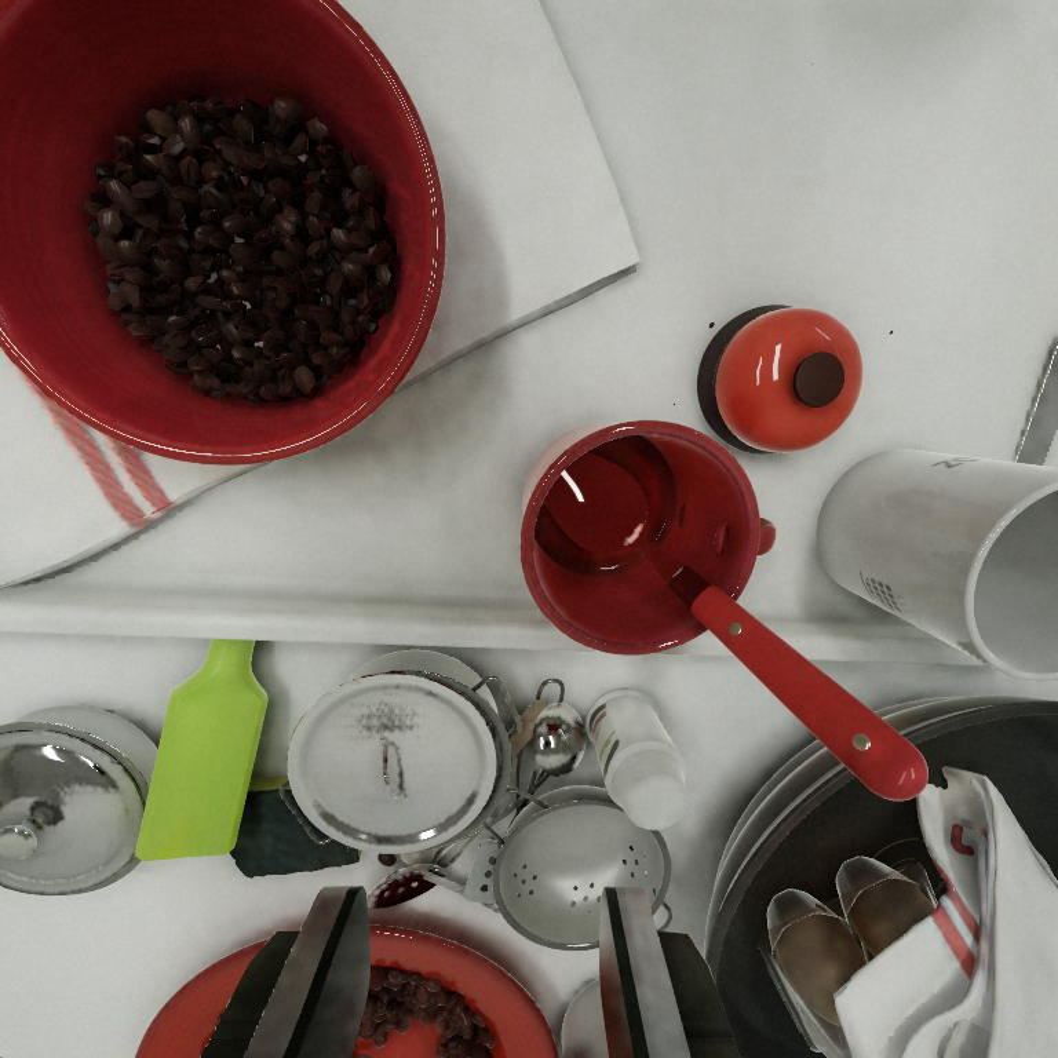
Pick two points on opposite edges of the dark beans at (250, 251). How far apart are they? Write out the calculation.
True size ≈ 4.4 cm
Opposite edges: (203, 256), (305, 247)
Size in the image = sqrt((305 - 203)^2 + (256 - 247)^2) = 102 px
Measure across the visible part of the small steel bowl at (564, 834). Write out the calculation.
True size ≈ 9.5 cm
Opposite edges: (493, 871), (670, 864)
Size in the image = sqrt((670 - 493)^2 + (871 - 864)^2) = 177 px
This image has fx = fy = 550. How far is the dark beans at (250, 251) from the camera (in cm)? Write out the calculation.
Depth = focal length * true size / size in the image = 550 * 4.4 / 102 = 23.7 cm
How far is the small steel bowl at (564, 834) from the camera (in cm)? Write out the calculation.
Depth = focal length * true size / size in the image = 550 * 9.5 / 177 = 29.5 cm
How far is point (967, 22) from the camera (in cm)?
24.5
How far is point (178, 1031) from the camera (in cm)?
32.0
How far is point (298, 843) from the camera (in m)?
0.304
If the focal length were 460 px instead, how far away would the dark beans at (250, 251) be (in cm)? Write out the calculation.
Depth = focal length * true size / size in the image = 460 * 4.4 / 102 = 19.8 cm
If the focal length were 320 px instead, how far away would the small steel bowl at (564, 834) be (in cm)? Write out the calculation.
Depth = focal length * true size / size in the image = 320 * 9.5 / 177 = 17.2 cm
